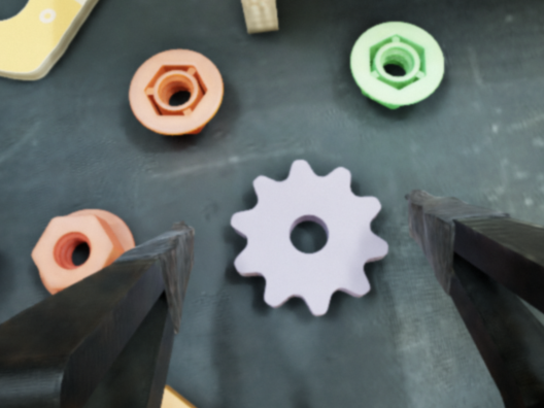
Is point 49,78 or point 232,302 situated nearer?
point 232,302

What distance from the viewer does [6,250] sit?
18.0cm

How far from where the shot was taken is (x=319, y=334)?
167 mm

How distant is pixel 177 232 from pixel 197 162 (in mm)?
50

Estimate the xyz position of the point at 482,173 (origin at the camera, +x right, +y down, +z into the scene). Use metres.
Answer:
(0.078, -0.011, 0.178)

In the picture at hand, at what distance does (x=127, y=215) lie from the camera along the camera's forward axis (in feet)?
0.594

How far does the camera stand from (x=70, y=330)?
0.086 m

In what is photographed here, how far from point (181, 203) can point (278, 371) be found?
6.8cm

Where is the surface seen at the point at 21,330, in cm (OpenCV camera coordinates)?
(-4.4, 2.2, 8.8)

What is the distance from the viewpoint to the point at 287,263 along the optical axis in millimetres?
163

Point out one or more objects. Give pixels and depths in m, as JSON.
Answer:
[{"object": "purple gear", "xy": [351, 246], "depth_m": 0.164}, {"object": "green round nut", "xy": [411, 45], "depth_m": 0.180}, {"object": "red round nut", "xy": [208, 88], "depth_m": 0.177}]

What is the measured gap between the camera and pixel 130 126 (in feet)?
0.624

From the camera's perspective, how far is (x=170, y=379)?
166 millimetres

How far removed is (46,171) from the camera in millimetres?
187

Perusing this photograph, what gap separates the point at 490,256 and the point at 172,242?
77 millimetres

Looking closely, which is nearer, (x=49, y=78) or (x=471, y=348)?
(x=471, y=348)
